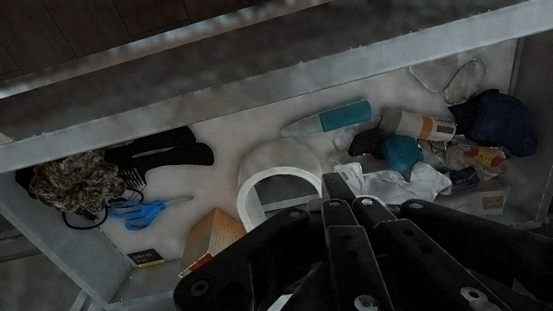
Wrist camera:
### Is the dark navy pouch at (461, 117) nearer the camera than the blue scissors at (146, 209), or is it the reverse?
the dark navy pouch

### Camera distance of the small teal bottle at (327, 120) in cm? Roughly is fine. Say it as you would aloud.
thirty-six centimetres

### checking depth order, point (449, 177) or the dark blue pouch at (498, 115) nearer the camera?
the dark blue pouch at (498, 115)

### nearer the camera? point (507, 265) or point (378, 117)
point (507, 265)

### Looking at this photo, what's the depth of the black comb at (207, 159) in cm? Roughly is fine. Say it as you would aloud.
forty-one centimetres

